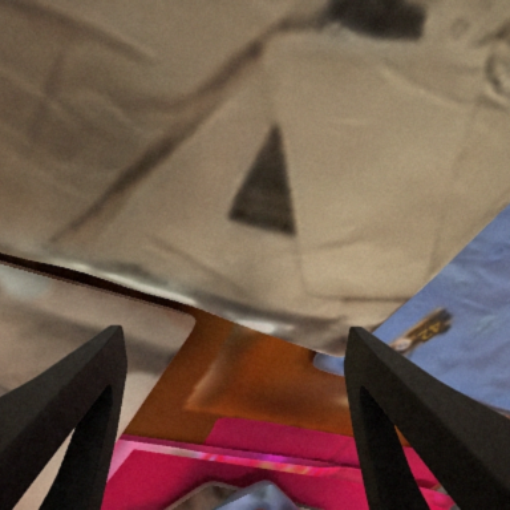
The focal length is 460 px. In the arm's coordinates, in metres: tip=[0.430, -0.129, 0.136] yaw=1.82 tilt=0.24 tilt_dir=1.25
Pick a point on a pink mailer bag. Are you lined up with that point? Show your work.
Pink mailer bag: at (124, 448)
Where the gripper would land: (199, 206)
Gap right in the image ≈ -0.055 m
Gap up in the image ≈ -0.218 m
Image right, in the arm's axes = (cos(yaw), sin(yaw)) = (cos(1.82), sin(1.82)) = (-0.247, 0.969)
Image up, in the arm's axes = (-sin(yaw), cos(yaw)) = (-0.969, -0.247)
Move = gap right × image right + gap up × image up = -0.055 × (-0.247, 0.969) + (-0.218) × (-0.969, -0.247) = (0.225, 0.001) m
Target = tip + move = (0.430, -0.129) + (0.225, 0.001) = (0.655, -0.128) m
Length of the move = √(0.225² + 0.001²) = 0.225 m
Lined up (within 0.02 m)? 0.225 ≥ 0.02, so no
